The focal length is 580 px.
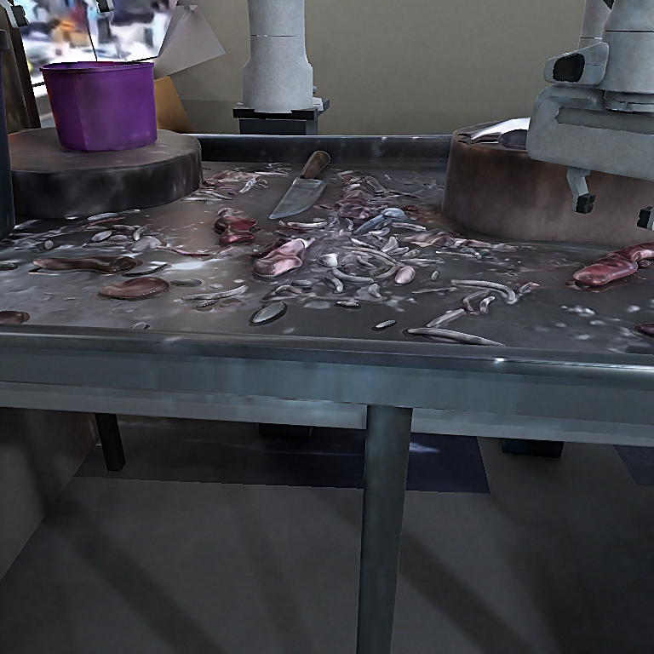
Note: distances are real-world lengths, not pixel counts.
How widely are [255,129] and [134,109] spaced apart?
1.247 ft

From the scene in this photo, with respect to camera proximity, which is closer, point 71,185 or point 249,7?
point 71,185

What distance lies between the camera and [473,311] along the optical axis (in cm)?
53.0

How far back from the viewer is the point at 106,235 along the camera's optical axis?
0.704 m

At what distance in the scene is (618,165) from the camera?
53.9cm

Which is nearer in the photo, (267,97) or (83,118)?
(83,118)

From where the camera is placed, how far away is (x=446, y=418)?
0.459 meters

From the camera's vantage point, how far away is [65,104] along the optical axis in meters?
0.824

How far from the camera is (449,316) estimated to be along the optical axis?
51.5 centimetres

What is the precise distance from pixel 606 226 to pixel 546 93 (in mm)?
199

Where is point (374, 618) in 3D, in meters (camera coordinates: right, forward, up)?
(0.047, 0.571, -0.289)

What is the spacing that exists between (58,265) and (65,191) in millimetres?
210

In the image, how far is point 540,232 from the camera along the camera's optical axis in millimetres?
703

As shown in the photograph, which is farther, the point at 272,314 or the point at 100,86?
the point at 100,86

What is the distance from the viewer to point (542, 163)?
66.5cm

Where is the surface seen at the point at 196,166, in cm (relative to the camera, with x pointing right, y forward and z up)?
(-20.5, 90.6, 25.2)

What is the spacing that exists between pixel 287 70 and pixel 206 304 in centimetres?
78.6
